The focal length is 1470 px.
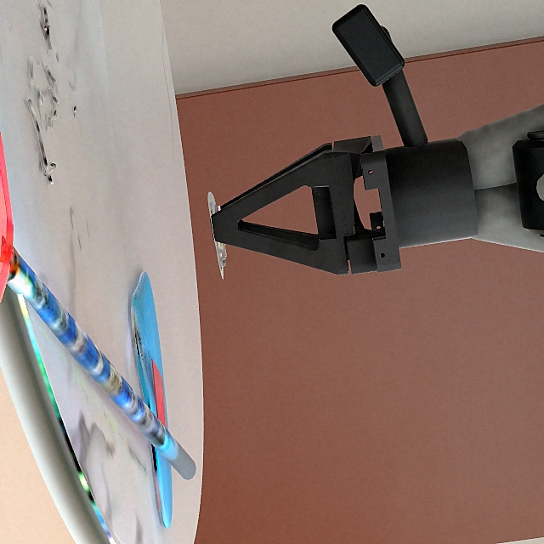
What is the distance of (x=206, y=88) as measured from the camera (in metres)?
2.422

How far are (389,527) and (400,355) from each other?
0.326 metres

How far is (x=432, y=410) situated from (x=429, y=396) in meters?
0.027

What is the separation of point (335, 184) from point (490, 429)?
1.816m

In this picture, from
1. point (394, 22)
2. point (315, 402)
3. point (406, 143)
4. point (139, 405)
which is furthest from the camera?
point (315, 402)

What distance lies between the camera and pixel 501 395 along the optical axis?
2.528 meters

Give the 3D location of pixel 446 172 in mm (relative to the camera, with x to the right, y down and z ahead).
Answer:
(95, -54, 798)

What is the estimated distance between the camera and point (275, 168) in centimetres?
241.5

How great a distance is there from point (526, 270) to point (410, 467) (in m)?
0.406

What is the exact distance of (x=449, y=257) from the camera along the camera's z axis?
96.67 inches

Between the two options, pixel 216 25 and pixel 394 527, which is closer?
pixel 216 25

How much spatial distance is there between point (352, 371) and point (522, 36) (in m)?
0.632

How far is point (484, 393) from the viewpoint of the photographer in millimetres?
2527

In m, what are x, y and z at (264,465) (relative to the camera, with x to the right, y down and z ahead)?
(-0.013, 0.340, 2.574)

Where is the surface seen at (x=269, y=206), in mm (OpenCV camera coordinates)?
(-5, -108, 2434)

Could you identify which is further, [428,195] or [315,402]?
[315,402]

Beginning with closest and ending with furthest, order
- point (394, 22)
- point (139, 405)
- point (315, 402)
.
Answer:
1. point (139, 405)
2. point (394, 22)
3. point (315, 402)

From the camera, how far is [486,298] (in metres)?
2.476

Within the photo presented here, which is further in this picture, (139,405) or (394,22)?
(394,22)

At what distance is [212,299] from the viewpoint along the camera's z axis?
2484mm

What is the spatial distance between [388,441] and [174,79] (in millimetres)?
727

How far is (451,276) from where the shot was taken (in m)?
2.465

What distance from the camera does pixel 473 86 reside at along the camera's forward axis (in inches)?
93.25
